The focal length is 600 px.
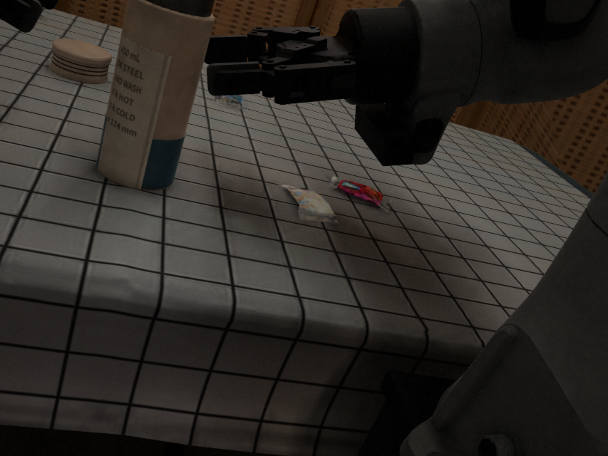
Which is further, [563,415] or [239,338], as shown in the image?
[239,338]

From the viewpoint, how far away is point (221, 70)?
16.76 inches

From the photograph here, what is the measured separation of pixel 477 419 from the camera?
0.299 m

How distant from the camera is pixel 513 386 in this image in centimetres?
28.1

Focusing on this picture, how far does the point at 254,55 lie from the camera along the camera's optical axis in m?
0.518

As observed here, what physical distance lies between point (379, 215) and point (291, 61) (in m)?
0.212

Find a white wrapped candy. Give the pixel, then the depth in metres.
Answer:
(307, 200), 0.552 metres

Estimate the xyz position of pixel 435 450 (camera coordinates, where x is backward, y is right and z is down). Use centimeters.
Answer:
(-30.6, 6.6, 11.2)

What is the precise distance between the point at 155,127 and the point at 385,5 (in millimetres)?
965

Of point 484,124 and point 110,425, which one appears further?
point 484,124

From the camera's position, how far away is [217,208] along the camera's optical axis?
496 mm

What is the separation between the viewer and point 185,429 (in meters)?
0.410

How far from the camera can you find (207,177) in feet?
1.787

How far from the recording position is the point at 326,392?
43.0 cm

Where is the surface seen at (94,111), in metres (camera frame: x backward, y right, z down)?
(-0.596, -0.210, -0.117)

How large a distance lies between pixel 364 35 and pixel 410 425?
0.281 m

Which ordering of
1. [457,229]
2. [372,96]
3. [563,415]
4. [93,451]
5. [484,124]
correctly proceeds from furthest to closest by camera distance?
[484,124], [93,451], [457,229], [372,96], [563,415]

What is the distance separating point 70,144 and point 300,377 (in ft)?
0.920

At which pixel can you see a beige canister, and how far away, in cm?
(155, 85), 43.8 cm
